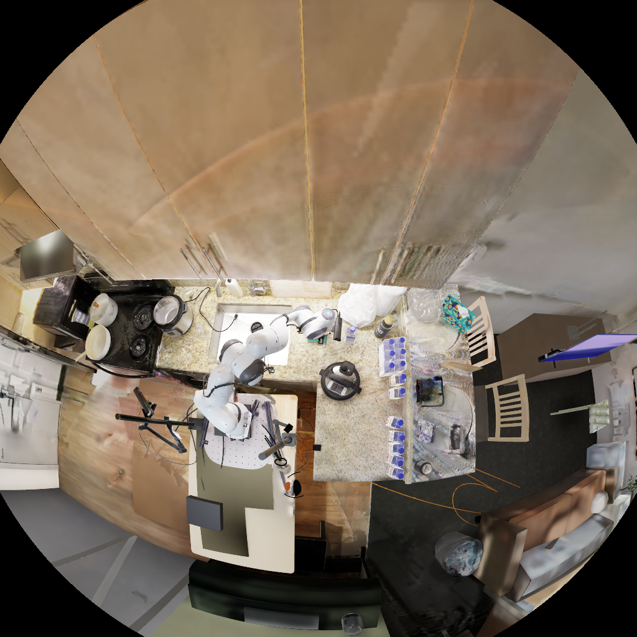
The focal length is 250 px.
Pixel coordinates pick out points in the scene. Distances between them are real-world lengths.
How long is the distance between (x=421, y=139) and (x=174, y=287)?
1.80 metres

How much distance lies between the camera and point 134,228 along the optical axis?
0.68 meters

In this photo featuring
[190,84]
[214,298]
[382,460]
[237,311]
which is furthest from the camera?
[237,311]

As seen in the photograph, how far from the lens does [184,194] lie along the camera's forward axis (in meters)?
0.57

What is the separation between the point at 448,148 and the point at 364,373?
1229 millimetres

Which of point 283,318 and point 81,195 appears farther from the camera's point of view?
point 283,318

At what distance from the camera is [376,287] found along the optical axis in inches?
55.26

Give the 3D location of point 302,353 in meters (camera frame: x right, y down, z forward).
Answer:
(-0.094, 0.205, 1.473)

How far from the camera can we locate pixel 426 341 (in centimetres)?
136.0

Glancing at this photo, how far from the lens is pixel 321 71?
0.29 m

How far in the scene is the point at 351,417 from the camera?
1.32 meters

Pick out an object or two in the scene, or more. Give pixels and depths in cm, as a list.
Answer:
- chair (481, 437): 142.2 cm
- wall cupboard door (488, 129): 33.0 cm
- cabinet door (102, 185): 47.4 cm

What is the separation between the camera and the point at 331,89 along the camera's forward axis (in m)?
0.32

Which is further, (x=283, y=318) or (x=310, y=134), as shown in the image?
(x=283, y=318)

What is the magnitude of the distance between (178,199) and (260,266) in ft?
1.31

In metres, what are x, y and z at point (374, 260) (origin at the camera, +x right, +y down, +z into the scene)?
(0.195, -0.199, 0.835)

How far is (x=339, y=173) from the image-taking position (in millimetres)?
516

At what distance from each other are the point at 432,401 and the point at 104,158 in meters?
1.66
